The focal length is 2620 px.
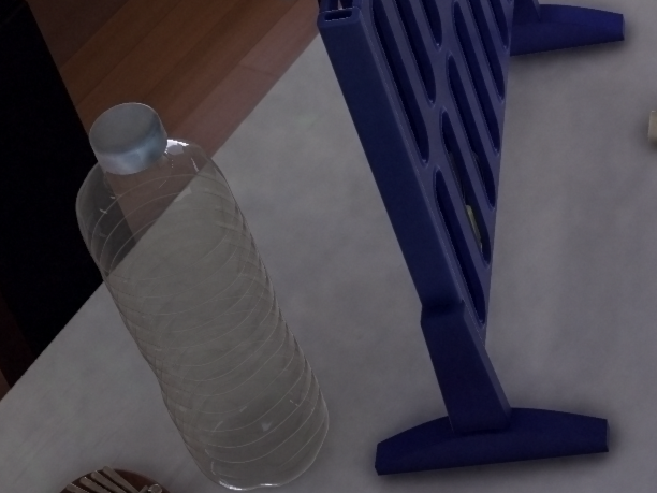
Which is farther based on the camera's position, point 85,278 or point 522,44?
point 85,278

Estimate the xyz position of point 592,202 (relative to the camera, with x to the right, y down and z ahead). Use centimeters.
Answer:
(12.2, -2.0, 121.8)

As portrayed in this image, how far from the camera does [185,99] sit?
7.732 ft

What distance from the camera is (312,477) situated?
1.15 m

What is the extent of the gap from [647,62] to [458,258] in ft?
0.71

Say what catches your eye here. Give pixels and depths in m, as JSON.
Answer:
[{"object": "blue rack", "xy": [429, 30], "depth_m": 1.073}, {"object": "clear plastic bottle", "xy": [243, 422], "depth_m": 1.110}]

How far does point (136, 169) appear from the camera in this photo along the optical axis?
3.374ft

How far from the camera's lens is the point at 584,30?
1.29 meters

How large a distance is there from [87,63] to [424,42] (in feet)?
4.59

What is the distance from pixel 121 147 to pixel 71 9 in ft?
4.91

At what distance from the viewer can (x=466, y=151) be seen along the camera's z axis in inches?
43.81

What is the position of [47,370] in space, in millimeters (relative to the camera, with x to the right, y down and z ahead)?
(-132, 58, 1242)

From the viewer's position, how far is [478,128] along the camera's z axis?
1.14 metres

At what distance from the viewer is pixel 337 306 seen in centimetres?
121.7

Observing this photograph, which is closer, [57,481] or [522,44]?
[57,481]

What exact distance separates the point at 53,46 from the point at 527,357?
1.37 meters

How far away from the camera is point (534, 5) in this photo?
1281 millimetres
